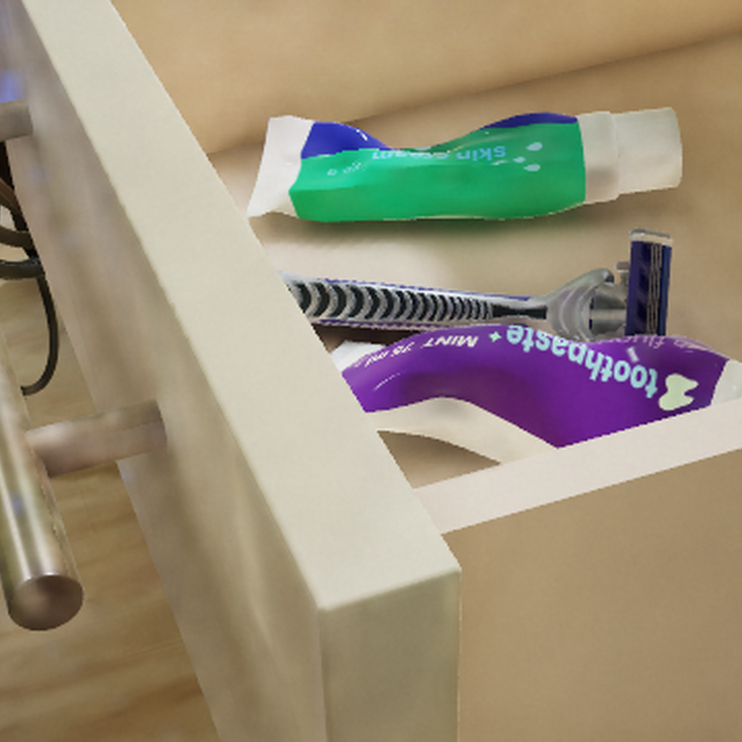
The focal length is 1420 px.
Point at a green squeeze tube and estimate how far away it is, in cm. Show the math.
Pixel: (390, 184)
Edges: (260, 169), (620, 163)
Size in the image = √((620 − 260)² + (169 − 163)²) = 360 px
Physical size ≈ 9.9 cm
Depth = focal length × physical size / size in the image = 1420 × 9.9 / 360 = 39.0 cm
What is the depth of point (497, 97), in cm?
45.1
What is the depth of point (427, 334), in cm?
31.9
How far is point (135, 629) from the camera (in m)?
1.207
